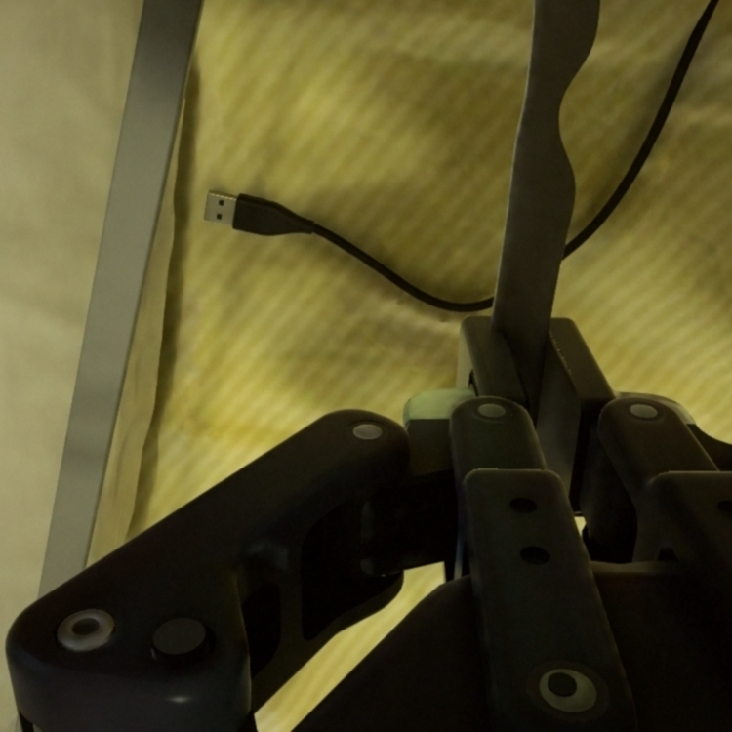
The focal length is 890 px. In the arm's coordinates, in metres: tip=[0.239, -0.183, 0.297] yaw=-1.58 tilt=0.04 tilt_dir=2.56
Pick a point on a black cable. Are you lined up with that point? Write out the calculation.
Black cable: at (235, 214)
Going straight down, the gripper lands at: (449, 132)
Gap right in the picture ≈ -0.085 m
Gap up in the picture ≈ -0.036 m
Picture right, in the arm's axes = (cos(yaw), sin(yaw)) = (cos(-1.58), sin(-1.58)) = (-0.009, -1.000)
Picture up, in the arm's axes = (-sin(yaw), cos(yaw)) = (1.000, -0.009)
Move = gap right × picture right + gap up × picture up = -0.085 × (-0.009, -1.000) + (-0.036) × (1.000, -0.009) = (-0.035, 0.085) m
Target = tip + move = (0.239, -0.183) + (-0.035, 0.085) = (0.204, -0.098) m
Distance to move = √((-0.035)² + 0.085²) = 0.092 m
Lined up (within 0.02 m)? 0.092 ≥ 0.02, so no
